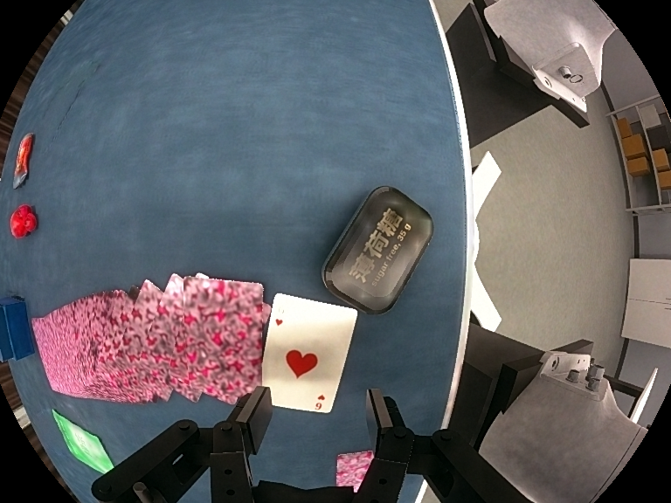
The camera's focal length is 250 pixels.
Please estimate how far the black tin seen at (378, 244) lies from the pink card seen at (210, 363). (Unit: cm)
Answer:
14.0 cm
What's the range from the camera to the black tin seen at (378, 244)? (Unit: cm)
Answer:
14.2 cm
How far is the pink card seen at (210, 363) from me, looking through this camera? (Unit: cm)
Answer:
14.7 cm
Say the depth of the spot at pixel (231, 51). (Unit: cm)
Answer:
15.1 cm
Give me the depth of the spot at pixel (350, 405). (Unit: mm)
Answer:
166 mm
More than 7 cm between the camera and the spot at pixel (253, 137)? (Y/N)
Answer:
Y
